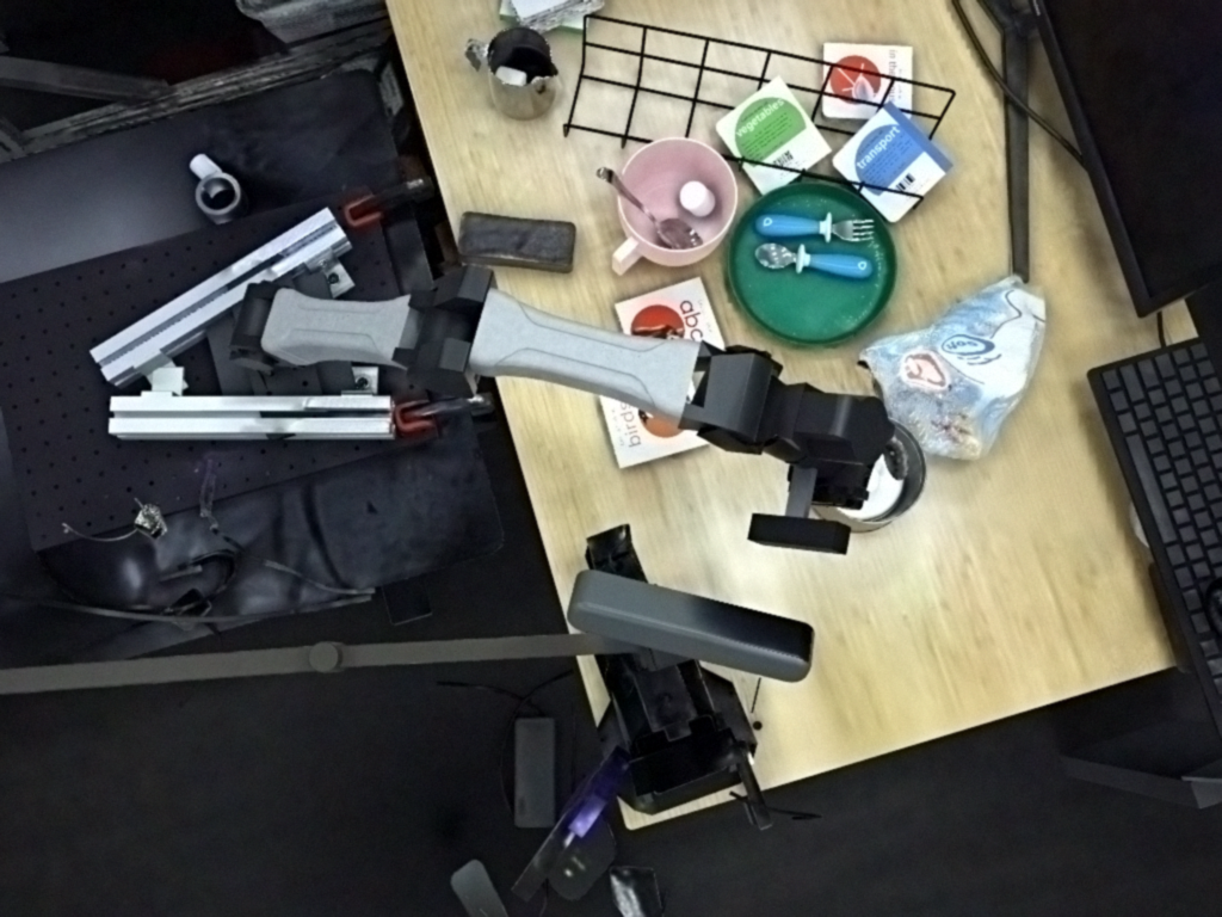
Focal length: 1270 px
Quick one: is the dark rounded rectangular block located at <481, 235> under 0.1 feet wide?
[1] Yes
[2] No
2
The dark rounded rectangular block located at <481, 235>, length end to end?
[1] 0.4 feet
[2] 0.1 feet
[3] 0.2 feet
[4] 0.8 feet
1
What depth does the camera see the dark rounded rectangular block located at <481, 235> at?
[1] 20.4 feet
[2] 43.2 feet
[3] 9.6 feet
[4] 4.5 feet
4
